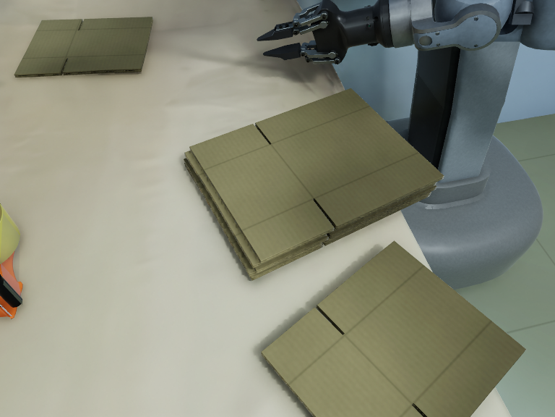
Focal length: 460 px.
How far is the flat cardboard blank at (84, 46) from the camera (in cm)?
82.1
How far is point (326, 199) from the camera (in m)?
0.572
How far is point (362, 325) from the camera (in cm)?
48.3
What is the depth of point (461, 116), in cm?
101.1
